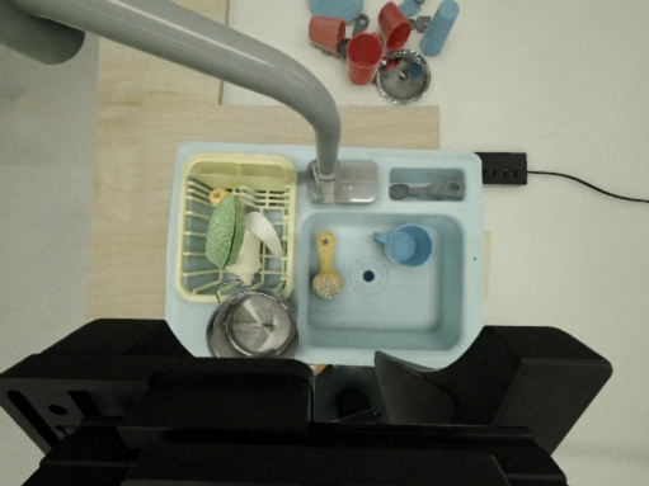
<question>the camera and the point at 601,152 more than 80 cm apart?</question>
<answer>No</answer>
<question>In this picture, how far from the camera is the green toy vegetable at 229,211?</question>
<answer>Approx. 23.4 cm</answer>
<question>Measure the silver pot lid at 399,75 to the yellow dish rack at 212,164, straight line.</question>
<answer>Approx. 35.4 cm</answer>
<question>how far is it the green toy vegetable at 229,211 to the grey utensil at 443,190</question>
<answer>Approx. 27.2 cm</answer>
<question>For this image, determine the depth of the grey faucet at 262,66.</question>
<answer>Approx. 8.0 cm</answer>
<question>For the blue cup at 441,26 and the grey utensil at 443,190, which is farther from the camera?</question>
<answer>The blue cup</answer>
<question>So which is further, the silver pot lid at 399,75 or the yellow dish rack at 212,164?</question>
<answer>The silver pot lid</answer>
